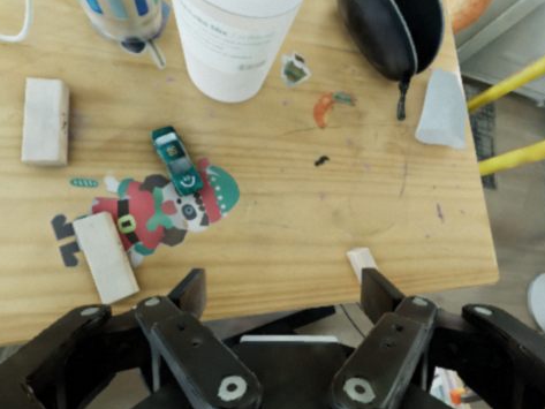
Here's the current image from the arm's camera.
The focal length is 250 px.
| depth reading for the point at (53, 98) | 0.225 metres |
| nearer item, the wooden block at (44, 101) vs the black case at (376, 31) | the wooden block |
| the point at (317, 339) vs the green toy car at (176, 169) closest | the point at (317, 339) |
